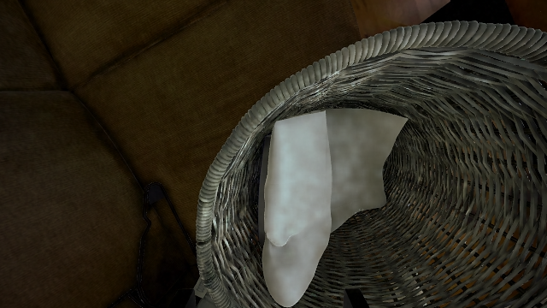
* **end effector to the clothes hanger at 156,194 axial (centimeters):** 32.8
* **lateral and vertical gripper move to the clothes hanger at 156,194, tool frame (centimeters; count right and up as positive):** -27.4, -7.5
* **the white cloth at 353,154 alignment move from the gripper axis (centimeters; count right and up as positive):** 10.6, 4.8
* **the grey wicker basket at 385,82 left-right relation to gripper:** right
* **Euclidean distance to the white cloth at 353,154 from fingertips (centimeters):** 19.1
